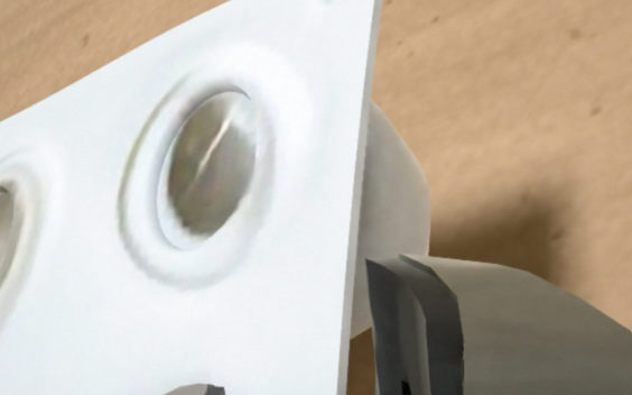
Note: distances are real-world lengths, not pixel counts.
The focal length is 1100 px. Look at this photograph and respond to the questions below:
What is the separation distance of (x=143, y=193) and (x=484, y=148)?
0.09 meters

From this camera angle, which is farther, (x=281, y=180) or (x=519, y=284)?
(x=281, y=180)

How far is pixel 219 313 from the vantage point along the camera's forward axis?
145mm

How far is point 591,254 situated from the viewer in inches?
8.07

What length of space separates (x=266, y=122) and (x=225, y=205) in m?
0.01

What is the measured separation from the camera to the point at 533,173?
0.725 feet

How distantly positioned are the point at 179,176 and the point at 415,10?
113mm

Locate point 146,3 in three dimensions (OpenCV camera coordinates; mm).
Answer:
(-53, -61, 349)

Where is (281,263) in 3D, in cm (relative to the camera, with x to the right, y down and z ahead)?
(-0.4, 0.8, 14.0)

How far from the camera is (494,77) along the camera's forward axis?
23.7 centimetres

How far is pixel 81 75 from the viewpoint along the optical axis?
362mm

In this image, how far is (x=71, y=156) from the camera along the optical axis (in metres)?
0.19

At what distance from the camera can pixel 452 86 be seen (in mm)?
245

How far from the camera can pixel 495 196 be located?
226mm

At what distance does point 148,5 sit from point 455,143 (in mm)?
145

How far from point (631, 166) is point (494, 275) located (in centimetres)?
11.9

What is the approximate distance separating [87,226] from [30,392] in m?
0.03

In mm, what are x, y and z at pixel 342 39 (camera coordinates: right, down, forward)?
(4, -22, 152)

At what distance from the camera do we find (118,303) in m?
0.16
